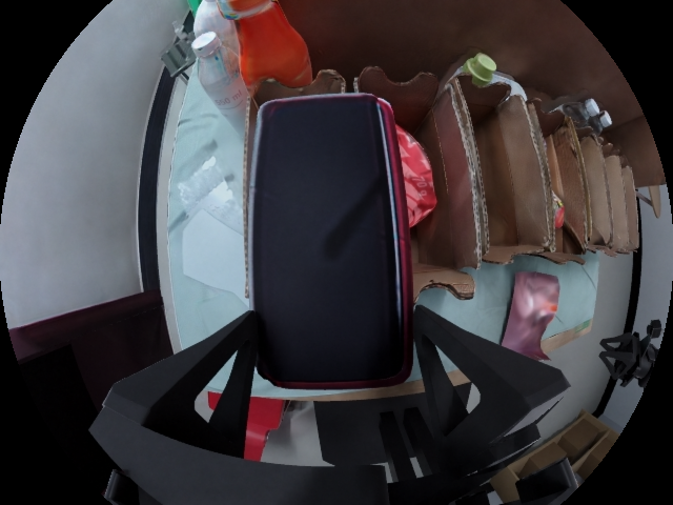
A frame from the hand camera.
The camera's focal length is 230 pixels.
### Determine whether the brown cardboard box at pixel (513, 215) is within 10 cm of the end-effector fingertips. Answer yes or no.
No

